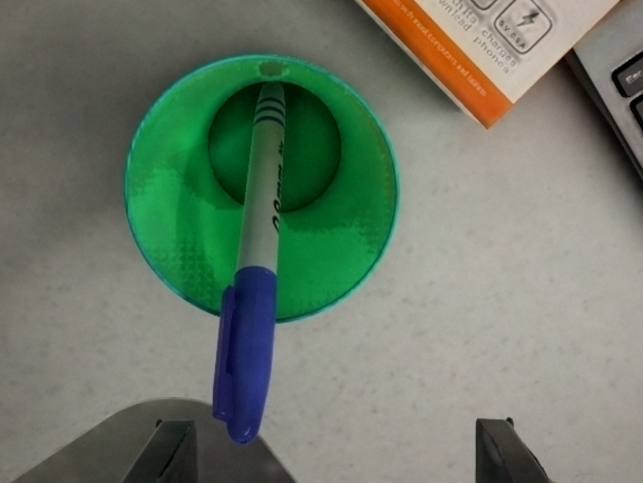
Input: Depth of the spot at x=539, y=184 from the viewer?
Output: Around 314 mm
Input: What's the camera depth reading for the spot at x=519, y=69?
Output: Around 260 mm
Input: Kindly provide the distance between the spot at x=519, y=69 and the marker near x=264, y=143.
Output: Around 84 mm
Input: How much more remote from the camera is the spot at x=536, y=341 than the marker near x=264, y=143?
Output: Around 60 mm
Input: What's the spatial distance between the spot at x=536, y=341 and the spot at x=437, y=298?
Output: Around 44 mm
